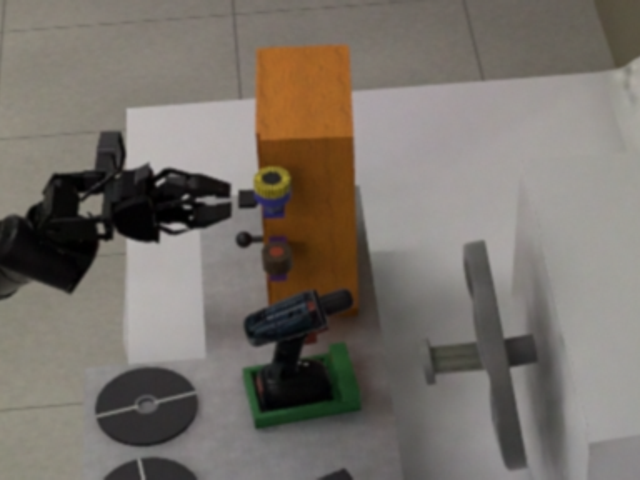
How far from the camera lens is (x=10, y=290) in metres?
2.58

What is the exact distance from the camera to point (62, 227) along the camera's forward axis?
2.38m

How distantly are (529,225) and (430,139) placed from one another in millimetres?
734

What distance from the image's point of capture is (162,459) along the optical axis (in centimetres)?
235.7

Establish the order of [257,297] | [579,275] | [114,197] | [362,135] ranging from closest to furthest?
[579,275] < [114,197] < [257,297] < [362,135]

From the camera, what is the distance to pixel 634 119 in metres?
3.09

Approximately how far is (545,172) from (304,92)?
0.34 meters

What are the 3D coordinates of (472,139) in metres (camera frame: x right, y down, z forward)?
(0.262, -0.173, 3.074)

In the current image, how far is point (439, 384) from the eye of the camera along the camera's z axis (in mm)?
2660

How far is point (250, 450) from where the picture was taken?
7.811 ft

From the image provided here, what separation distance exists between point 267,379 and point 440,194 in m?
0.69

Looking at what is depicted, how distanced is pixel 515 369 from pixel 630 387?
492mm

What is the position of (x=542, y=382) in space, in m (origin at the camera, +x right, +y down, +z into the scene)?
(0.292, 0.187, 2.343)

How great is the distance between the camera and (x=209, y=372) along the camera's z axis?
248.8 centimetres

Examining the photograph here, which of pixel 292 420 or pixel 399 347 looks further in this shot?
pixel 399 347

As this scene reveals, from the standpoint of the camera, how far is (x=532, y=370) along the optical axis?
2422mm

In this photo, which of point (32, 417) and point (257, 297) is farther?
point (32, 417)
